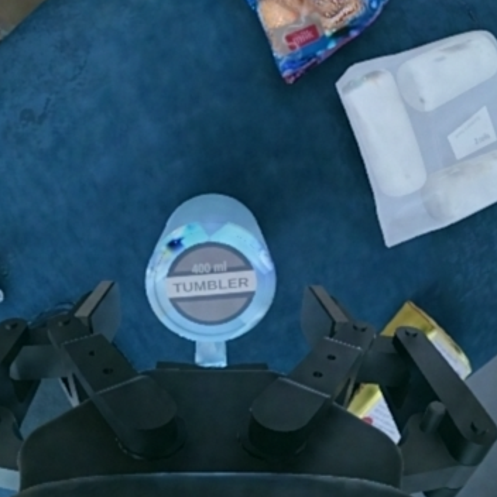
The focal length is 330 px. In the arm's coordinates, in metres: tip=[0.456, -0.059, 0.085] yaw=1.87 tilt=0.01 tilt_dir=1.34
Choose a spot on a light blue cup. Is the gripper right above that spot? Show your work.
Light blue cup: at (204, 283)
Going straight down, the gripper lands at: (211, 289)
Error right in the picture ≈ -0.003 m
Error up in the picture ≈ 0.003 m
Picture right, in the arm's axes = (cos(yaw), sin(yaw)) = (cos(1.87), sin(1.87)) = (-0.295, 0.956)
Picture up, in the arm's axes = (-sin(yaw), cos(yaw)) = (-0.956, -0.295)
Move = error right × picture right + error up × picture up = -0.003 × (-0.295, 0.956) + 0.003 × (-0.956, -0.295) = (-0.002, -0.004) m
Target = tip + move = (0.456, -0.059) + (-0.002, -0.004) = (0.454, -0.063) m
Distance to move = √((-0.002)² + (-0.004)²) = 0.004 m
Lined up (within 0.02 m)? 0.004 < 0.02, so yes
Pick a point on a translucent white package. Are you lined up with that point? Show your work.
Translucent white package: at (405, 129)
Going straight down, the gripper lands at: (211, 289)
Error right in the picture ≈ 0.135 m
Error up in the picture ≈ 0.094 m
Picture right, in the arm's axes = (cos(yaw), sin(yaw)) = (cos(1.87), sin(1.87)) = (-0.295, 0.956)
Picture up, in the arm's axes = (-sin(yaw), cos(yaw)) = (-0.956, -0.295)
Move = error right × picture right + error up × picture up = 0.135 × (-0.295, 0.956) + 0.094 × (-0.956, -0.295) = (-0.130, 0.101) m
Target = tip + move = (0.456, -0.059) + (-0.130, 0.101) = (0.326, 0.042) m
Distance to move = √((-0.130)² + 0.101²) = 0.165 m
Lined up (within 0.02 m)? 0.165 ≥ 0.02, so no
